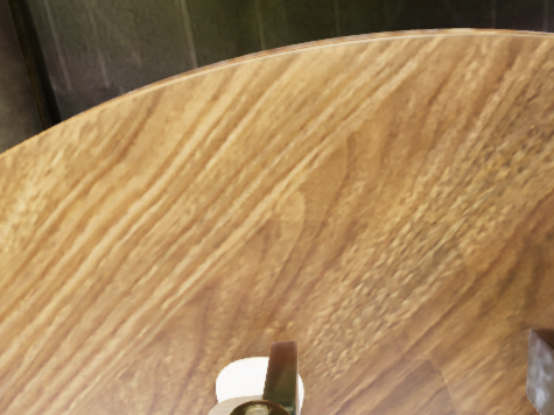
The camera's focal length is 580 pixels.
* **pixel (498, 222) along-axis distance ahead of gripper:** 7.1 cm.
* **fingertip-to-pixel (483, 103) distance:** 10.3 cm.
* **pixel (498, 222) lateral side vs the fingertips:** Right.
* **offset from gripper axis to pixel (521, 260):** Right by 6.1 cm and up by 0.9 cm.
